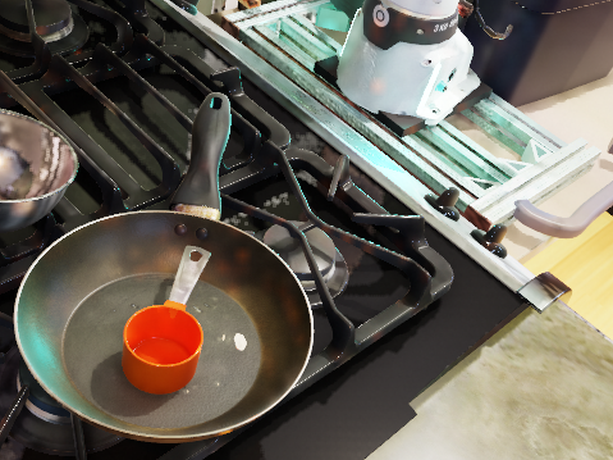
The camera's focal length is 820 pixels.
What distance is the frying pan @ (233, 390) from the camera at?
roughly 22.6 inches
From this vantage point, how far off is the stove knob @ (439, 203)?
roughly 34.8 inches
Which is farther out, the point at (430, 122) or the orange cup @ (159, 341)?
the point at (430, 122)
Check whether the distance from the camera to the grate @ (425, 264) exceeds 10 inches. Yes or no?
yes
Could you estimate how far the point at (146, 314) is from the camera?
roughly 22.4 inches
